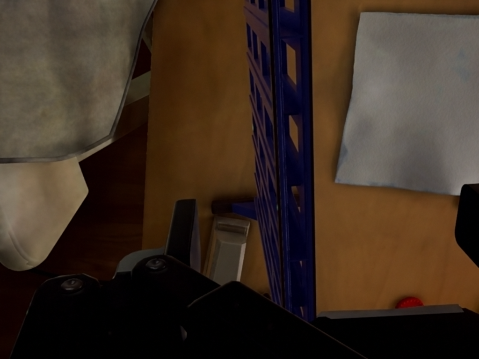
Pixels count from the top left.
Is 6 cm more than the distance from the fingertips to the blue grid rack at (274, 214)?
Nope
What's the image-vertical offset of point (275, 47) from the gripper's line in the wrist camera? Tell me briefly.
Just 4.6 cm up.
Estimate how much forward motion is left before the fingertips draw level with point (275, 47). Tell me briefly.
About 4.6 cm.
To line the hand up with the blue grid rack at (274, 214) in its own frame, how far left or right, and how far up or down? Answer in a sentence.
It's 0.7 cm left and 4.6 cm down in the gripper's frame.
